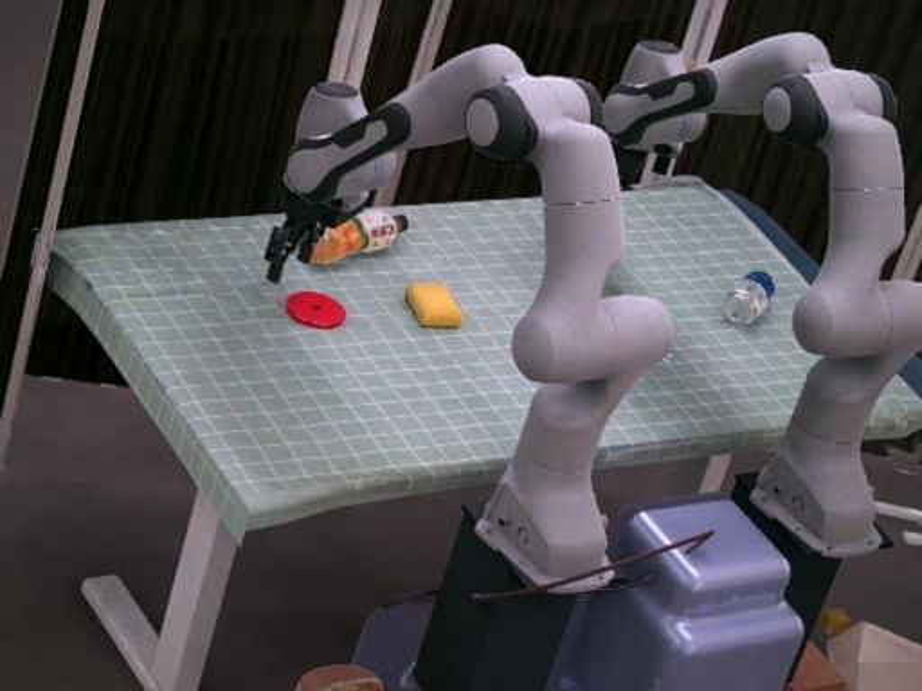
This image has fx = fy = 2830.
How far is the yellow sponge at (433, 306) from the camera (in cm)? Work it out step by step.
True size ≈ 7.7 cm
Edge pixels: (409, 306), (456, 306)
Size in the image = 456 - 409 = 47 px
Distance = focal length * true size / size in the image = 2830 * 7.7 / 47 = 463.6 cm
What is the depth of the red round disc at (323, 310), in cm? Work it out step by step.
True size ≈ 9.8 cm
Edge pixels: (286, 310), (345, 310)
Size in the image = 345 - 286 = 59 px
Distance = focal length * true size / size in the image = 2830 * 9.8 / 59 = 470.1 cm
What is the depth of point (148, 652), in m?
4.80
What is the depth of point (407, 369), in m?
4.42
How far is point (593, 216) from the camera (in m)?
3.91
